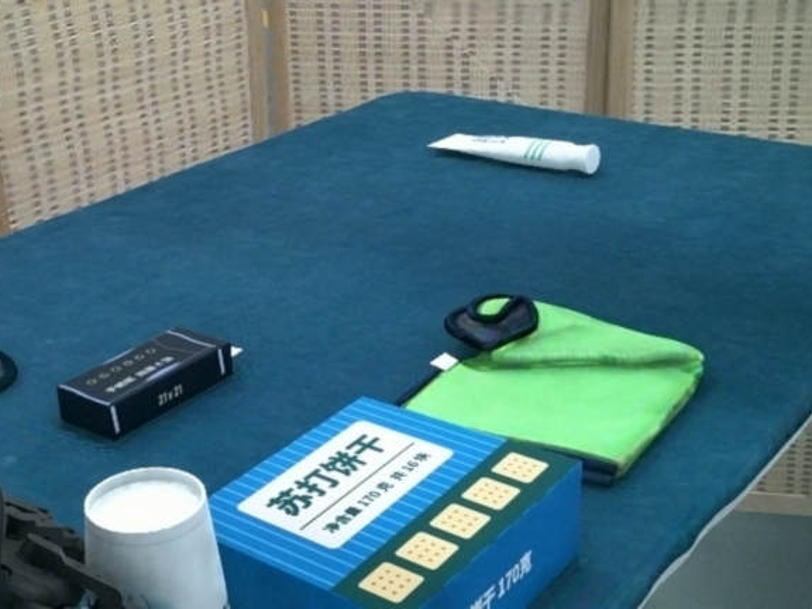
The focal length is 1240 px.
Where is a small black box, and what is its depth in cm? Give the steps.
Pixel: (138, 379)
Edge pixels: (67, 422), (228, 342)
Size in pixels = √((228 − 67)² + (422 − 342)²) = 180 px
True size ≈ 12.3 cm
Depth = focal length × true size / size in pixels = 1240 × 12.3 / 180 = 84.7 cm
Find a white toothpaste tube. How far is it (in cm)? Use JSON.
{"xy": [489, 148], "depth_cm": 128.8}
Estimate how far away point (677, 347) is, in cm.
82.6
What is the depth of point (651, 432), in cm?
74.7
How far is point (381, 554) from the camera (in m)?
0.565
